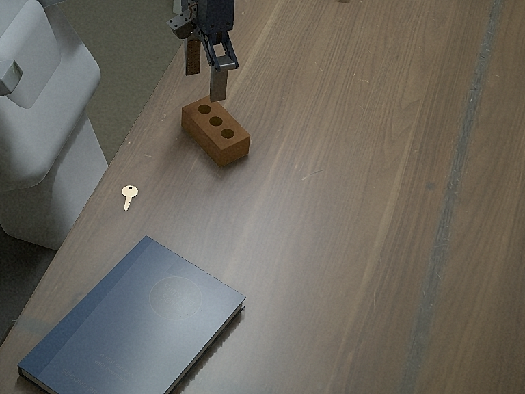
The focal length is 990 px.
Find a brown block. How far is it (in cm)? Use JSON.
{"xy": [221, 126], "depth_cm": 142.6}
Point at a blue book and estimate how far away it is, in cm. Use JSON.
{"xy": [179, 323], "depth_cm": 122.2}
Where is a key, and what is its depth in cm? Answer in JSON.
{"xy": [132, 191], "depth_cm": 137.9}
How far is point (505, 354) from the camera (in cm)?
127.0
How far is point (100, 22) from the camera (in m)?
2.910
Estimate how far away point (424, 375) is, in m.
1.238
